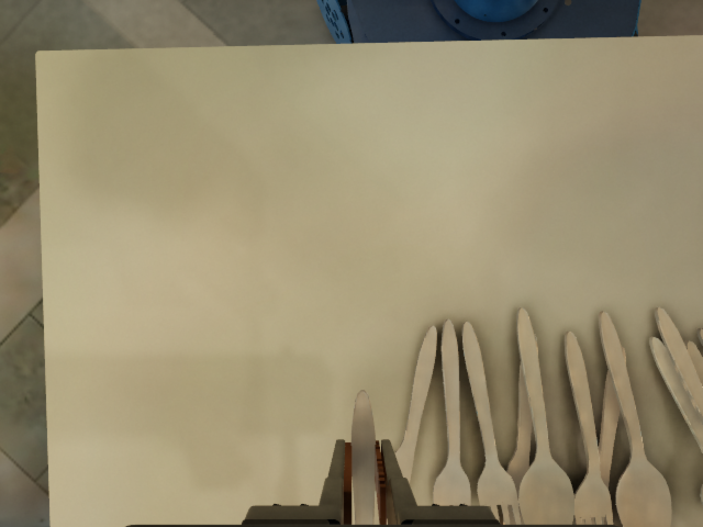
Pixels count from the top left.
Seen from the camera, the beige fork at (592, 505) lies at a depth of 26 cm.
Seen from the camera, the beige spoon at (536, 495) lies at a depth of 26 cm.
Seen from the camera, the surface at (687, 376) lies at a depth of 25 cm.
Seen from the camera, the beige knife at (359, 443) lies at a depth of 18 cm.
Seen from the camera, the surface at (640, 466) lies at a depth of 25 cm.
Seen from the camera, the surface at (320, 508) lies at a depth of 11 cm.
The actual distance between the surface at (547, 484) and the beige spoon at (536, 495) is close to 1 cm.
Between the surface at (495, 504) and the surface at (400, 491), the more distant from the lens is the surface at (495, 504).
